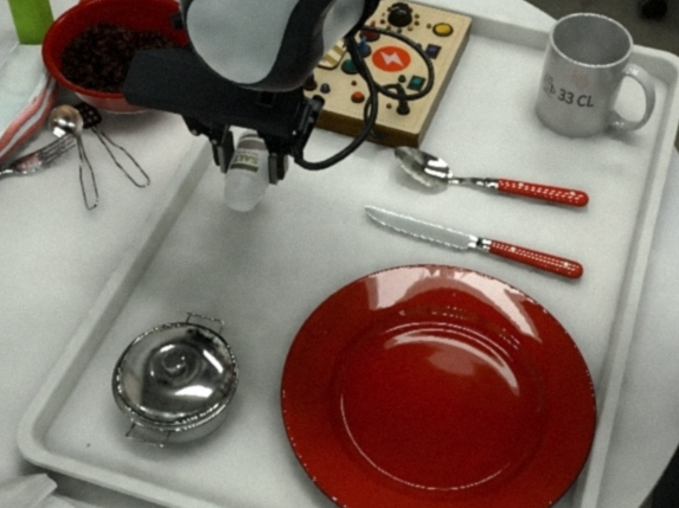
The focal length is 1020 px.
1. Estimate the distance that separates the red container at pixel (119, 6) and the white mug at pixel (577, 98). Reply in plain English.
Straight-line distance, the red container at pixel (119, 6) to the white mug at pixel (577, 98): 19.5 inches.
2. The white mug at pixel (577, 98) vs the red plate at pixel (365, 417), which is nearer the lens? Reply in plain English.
Looking at the white mug at pixel (577, 98) and the red plate at pixel (365, 417), what sits nearer the lens is the red plate.
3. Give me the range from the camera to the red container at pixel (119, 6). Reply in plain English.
The depth of the red container at pixel (119, 6) is 43.7 inches.
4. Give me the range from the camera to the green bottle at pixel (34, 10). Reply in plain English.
The green bottle at pixel (34, 10) appears at a camera distance of 42.4 inches.
